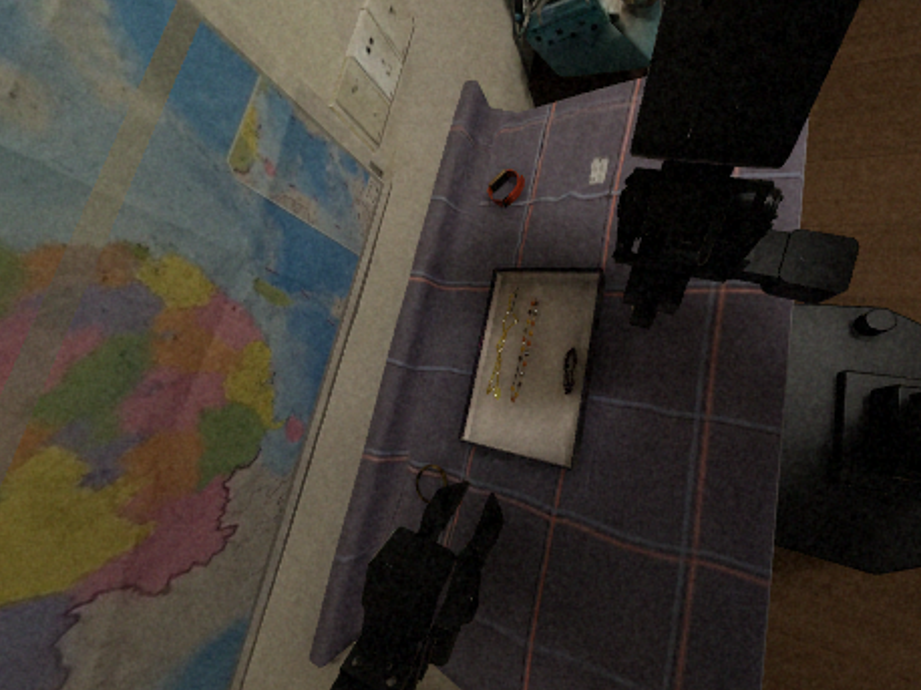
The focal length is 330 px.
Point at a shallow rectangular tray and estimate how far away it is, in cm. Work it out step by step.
Pixel: (523, 431)
Endpoints: (517, 456), (546, 268)
Apparent size = sqrt((546 - 517)^2 + (456 - 268)^2) = 190 px
Actual size: about 31.9 cm
Depth = focal length * actual size / apparent size = 330 * 31.9 / 190 = 55.4 cm
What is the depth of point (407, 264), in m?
0.655
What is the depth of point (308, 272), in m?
0.484
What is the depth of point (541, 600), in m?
0.474
